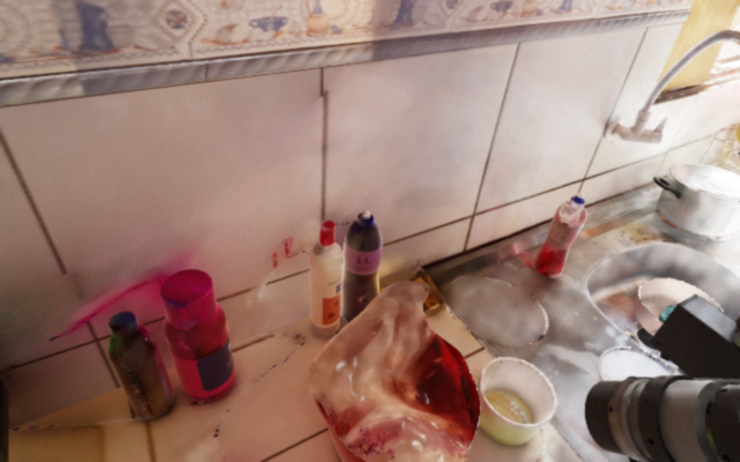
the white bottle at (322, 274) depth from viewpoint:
76.1 centimeters
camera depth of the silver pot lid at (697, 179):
124.0 centimeters
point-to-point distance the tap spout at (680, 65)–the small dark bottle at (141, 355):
110.8 centimeters
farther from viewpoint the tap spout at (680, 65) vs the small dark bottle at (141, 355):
the tap spout
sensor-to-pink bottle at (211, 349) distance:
67.6 centimeters
